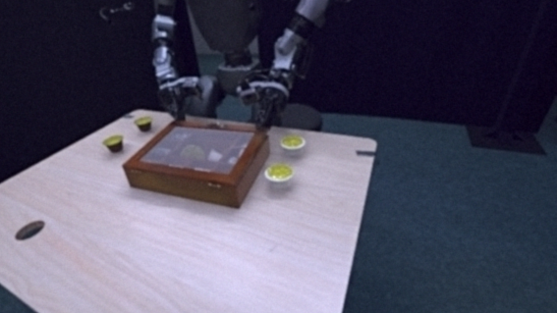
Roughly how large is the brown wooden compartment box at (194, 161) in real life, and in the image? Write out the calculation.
True span ≈ 27.7 cm
Opposite edges: (131, 156), (261, 168)
Span in pixels = √((261 - 131)² + (168 - 156)²) = 131 px
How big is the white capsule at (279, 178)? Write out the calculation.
True span ≈ 5.0 cm
Opposite edges: (279, 164), (279, 190)
Span in pixels = 190 - 164 = 26 px
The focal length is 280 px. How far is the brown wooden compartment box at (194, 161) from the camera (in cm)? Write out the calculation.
Depth = focal length × true span / span in pixels = 280 × 27.7 / 131 = 59.2 cm
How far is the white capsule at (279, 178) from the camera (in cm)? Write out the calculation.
Depth = focal length × true span / span in pixels = 280 × 5.0 / 26 = 53.8 cm
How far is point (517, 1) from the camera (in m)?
1.431
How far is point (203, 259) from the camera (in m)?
0.420
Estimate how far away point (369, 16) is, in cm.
177.6
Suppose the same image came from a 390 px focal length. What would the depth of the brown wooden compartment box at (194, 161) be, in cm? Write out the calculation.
Depth = focal length × true span / span in pixels = 390 × 27.7 / 131 = 82.5 cm
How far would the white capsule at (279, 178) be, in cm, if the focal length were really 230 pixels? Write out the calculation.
Depth = focal length × true span / span in pixels = 230 × 5.0 / 26 = 44.2 cm
